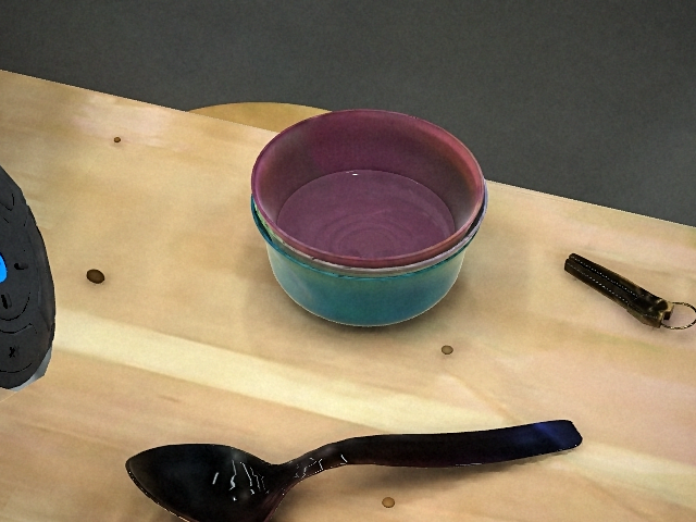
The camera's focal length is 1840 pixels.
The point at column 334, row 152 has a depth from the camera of 99.7 cm.
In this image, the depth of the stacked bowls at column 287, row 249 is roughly 92.4 cm.
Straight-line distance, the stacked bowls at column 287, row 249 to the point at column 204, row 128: 17.7 cm.
